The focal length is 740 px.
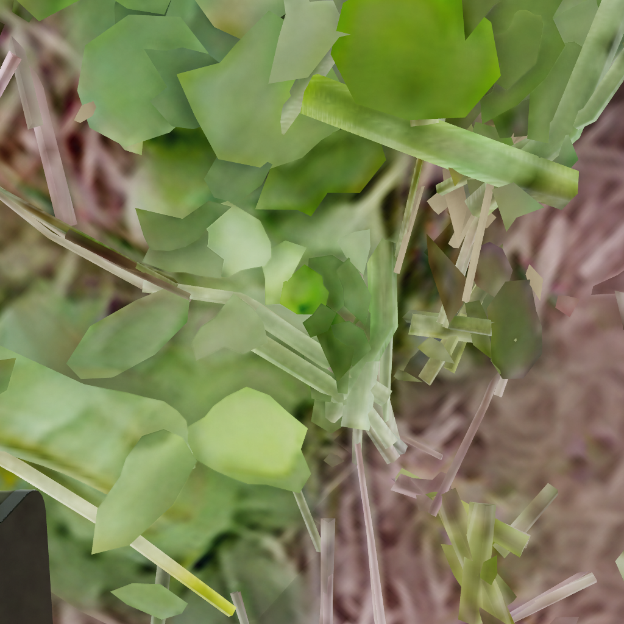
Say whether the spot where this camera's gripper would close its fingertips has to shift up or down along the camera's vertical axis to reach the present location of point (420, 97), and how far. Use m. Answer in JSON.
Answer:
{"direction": "up", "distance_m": 0.067}

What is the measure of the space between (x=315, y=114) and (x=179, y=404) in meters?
0.114

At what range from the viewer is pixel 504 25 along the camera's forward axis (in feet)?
0.448

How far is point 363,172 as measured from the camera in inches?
7.57

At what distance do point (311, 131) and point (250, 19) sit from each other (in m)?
0.029

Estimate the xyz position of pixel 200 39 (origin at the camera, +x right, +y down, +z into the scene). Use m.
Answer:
(-0.030, -0.073, 0.196)

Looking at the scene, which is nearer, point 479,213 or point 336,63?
point 336,63

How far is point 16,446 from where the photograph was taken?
207 millimetres

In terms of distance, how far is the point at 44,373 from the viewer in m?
0.193

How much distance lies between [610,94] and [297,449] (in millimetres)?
131

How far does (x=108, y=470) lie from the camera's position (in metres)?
0.221

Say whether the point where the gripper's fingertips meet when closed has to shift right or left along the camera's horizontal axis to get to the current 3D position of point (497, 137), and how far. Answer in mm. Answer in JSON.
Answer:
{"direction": "right", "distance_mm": 37}

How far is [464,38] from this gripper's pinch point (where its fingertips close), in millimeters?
91

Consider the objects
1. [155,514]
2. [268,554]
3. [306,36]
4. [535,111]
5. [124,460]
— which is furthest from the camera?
[268,554]

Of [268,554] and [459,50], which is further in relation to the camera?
[268,554]

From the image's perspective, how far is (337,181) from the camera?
19.4 cm

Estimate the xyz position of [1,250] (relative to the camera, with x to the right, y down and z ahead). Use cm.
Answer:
(-10.1, -2.0, 24.1)

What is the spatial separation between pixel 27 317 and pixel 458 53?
165mm

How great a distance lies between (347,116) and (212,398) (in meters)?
0.114

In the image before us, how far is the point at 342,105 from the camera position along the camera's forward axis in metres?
0.155

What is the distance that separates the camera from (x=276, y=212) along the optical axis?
0.675ft

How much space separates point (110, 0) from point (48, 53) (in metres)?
0.028

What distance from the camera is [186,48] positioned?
159 mm

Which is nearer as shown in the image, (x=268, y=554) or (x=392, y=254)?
(x=392, y=254)

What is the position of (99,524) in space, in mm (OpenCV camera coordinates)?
(-53, 53, 185)

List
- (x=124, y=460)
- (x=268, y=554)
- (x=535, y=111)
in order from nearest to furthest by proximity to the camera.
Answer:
(x=535, y=111)
(x=124, y=460)
(x=268, y=554)

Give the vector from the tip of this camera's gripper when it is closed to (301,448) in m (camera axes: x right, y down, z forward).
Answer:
(-0.011, 0.020, 0.168)
